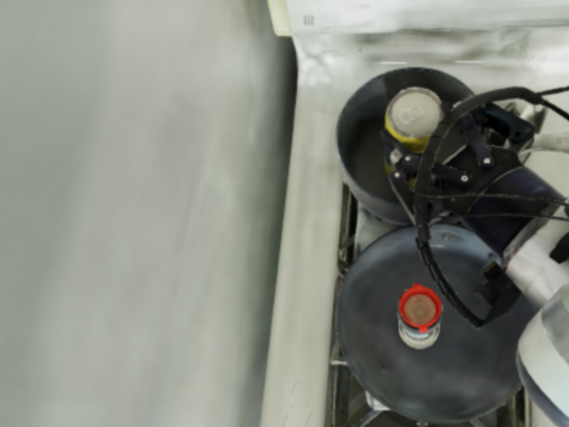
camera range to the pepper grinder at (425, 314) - 53.8 cm.
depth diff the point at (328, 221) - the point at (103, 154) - 36.0 cm.
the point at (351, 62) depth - 78.0 cm.
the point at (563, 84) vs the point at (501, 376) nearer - The point at (501, 376).
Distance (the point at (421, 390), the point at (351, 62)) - 43.1 cm.
